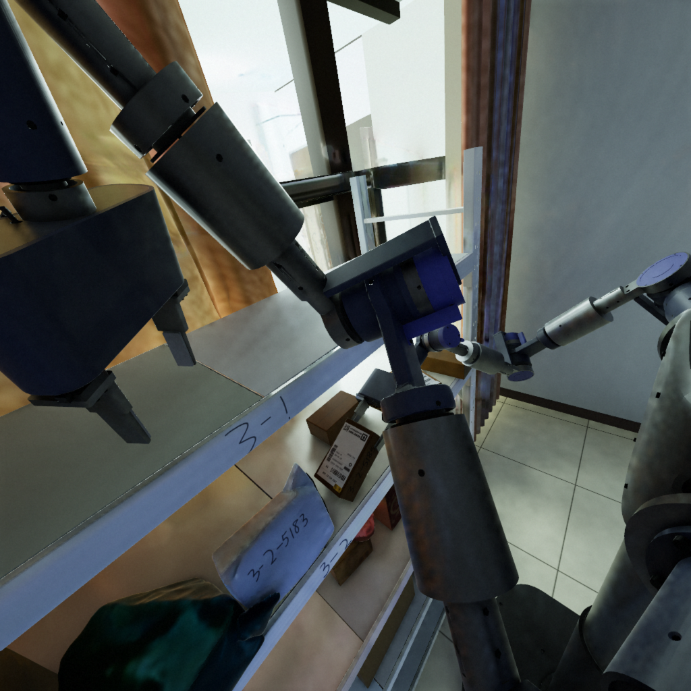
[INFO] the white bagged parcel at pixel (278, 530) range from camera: 47 centimeters
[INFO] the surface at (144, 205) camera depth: 22 centimeters
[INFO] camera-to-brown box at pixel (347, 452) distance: 62 centimeters
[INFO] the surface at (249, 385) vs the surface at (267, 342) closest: The surface at (249, 385)
